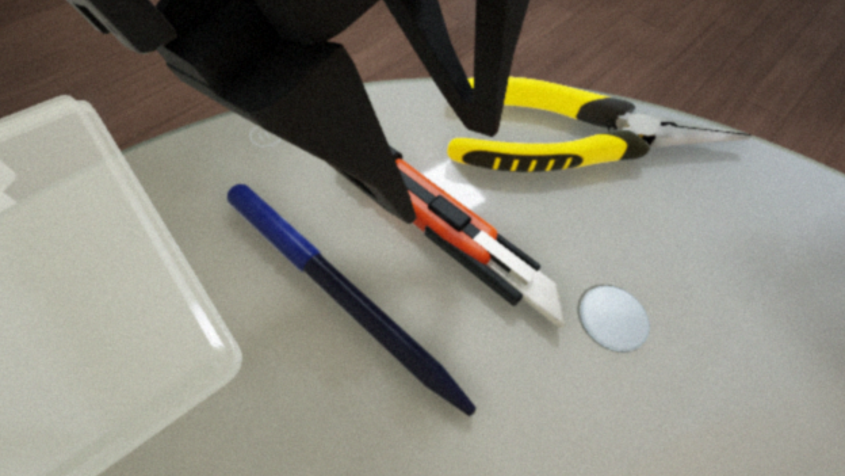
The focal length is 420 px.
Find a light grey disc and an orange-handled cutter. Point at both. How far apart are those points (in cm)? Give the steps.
Light grey disc: at (612, 318), depth ≈ 17.3 cm
Orange-handled cutter: at (503, 266), depth ≈ 17.4 cm
Gap in the image plane ≈ 4.9 cm
Depth gap = 17.4 - 17.3 = 0.1 cm
Distance = √(gap in the image plane² + depth gap²) = √(4.9² + 0.1²) = 4.9 cm
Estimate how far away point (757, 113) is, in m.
1.315
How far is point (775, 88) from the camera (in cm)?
138.0
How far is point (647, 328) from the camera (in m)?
0.171
